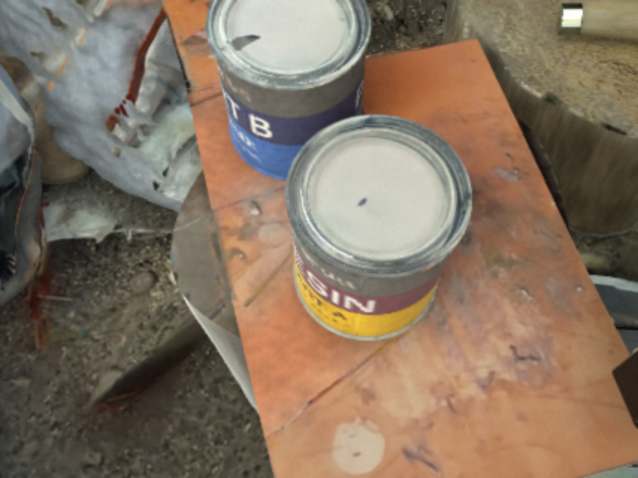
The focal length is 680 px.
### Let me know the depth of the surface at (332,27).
41.1 centimeters

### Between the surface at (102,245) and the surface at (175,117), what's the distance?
21.1 centimeters

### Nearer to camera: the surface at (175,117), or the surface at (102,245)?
the surface at (175,117)

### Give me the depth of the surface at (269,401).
42.7 centimeters

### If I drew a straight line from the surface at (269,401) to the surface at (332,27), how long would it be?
23.4 centimeters

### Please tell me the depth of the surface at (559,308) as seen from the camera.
45.5 centimeters

